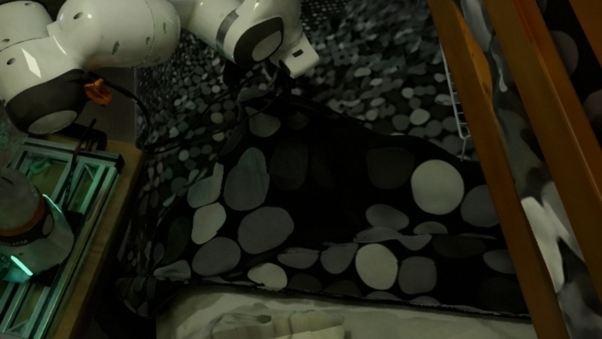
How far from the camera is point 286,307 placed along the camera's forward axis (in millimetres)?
1474

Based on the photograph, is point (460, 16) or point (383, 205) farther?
point (383, 205)

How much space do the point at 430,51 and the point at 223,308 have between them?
0.821 metres

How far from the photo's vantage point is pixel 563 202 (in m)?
0.625

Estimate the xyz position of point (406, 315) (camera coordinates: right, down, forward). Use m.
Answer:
(0.213, 0.293, 1.448)

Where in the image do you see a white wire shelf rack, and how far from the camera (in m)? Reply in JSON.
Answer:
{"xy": [468, 137], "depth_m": 1.464}

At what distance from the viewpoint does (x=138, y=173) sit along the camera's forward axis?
1688 mm

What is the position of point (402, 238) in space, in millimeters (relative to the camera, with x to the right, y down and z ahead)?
(213, 144, 1503)

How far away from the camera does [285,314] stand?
1.352 m

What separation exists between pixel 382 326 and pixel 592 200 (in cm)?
92.2

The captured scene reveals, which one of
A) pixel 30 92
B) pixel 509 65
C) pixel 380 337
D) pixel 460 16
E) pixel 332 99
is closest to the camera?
pixel 509 65

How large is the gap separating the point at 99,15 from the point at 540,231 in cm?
63.1

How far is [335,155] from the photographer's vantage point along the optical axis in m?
1.587

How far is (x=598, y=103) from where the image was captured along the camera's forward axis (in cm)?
65.1

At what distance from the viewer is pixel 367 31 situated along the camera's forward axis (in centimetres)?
183.1

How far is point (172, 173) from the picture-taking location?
1668mm

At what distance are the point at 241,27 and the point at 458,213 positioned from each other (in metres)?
0.622

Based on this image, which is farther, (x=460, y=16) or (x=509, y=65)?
(x=460, y=16)
